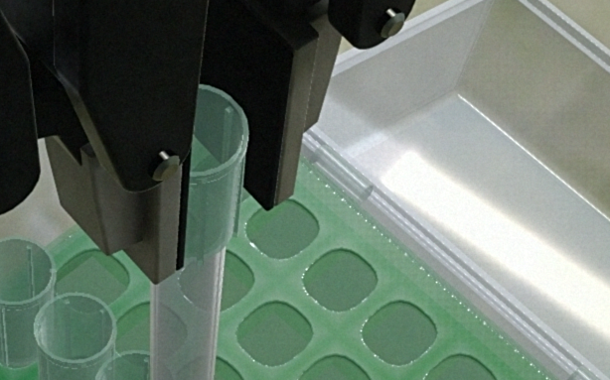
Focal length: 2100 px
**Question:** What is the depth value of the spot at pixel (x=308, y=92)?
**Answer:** 27.8 centimeters.

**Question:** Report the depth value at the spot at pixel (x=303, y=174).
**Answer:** 43.4 centimeters.

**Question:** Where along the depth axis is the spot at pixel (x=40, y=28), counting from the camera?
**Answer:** 23.2 centimeters.

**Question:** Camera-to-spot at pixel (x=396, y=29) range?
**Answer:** 26.3 centimeters.

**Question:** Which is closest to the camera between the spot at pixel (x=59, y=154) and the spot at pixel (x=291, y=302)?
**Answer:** The spot at pixel (x=59, y=154).

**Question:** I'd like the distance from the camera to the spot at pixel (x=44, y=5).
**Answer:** 22.7 centimeters.

